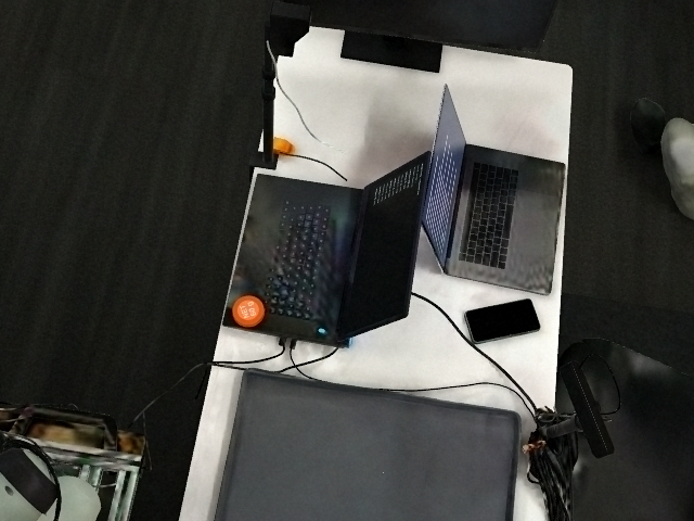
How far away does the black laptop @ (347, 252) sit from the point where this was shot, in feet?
7.4

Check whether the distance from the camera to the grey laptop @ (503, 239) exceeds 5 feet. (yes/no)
yes

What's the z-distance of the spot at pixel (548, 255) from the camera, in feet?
7.6

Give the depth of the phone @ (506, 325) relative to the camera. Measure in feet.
7.3

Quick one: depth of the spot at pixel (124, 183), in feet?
10.4

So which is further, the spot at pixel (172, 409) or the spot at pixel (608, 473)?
spot at pixel (172, 409)

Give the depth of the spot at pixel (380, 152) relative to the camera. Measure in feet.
7.9

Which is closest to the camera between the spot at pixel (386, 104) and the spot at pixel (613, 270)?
spot at pixel (386, 104)

